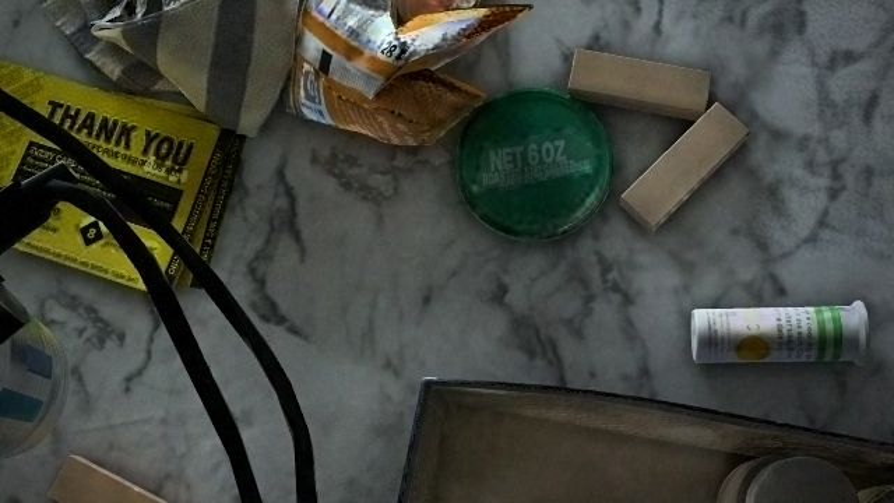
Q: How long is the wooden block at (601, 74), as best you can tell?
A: My estimate is 7.6cm.
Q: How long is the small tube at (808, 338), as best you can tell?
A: My estimate is 7.5cm.
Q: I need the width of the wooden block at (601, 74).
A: My estimate is 2.8cm.
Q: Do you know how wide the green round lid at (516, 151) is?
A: Probably around 8.7cm.
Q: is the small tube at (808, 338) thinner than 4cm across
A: yes
